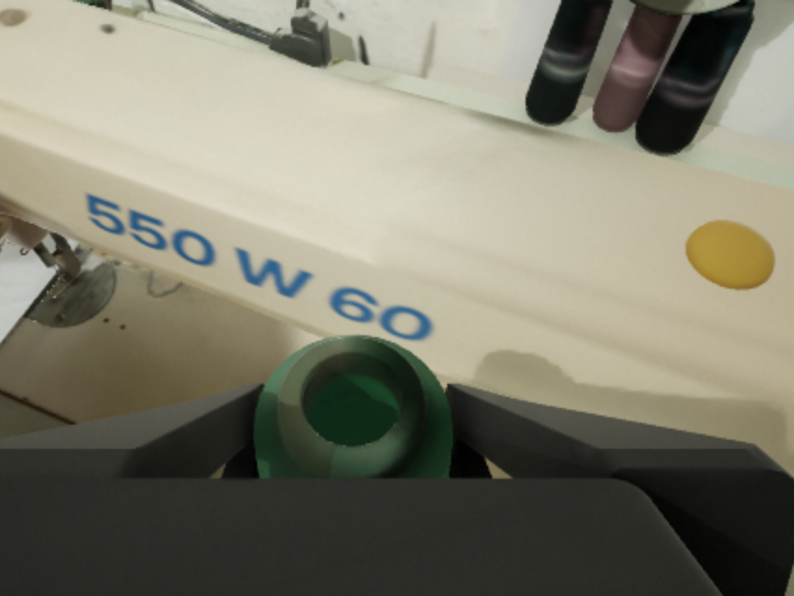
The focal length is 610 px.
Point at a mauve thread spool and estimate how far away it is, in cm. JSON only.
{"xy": [645, 41], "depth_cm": 44.3}
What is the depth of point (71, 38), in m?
0.25
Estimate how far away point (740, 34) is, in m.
0.41
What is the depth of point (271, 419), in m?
0.12
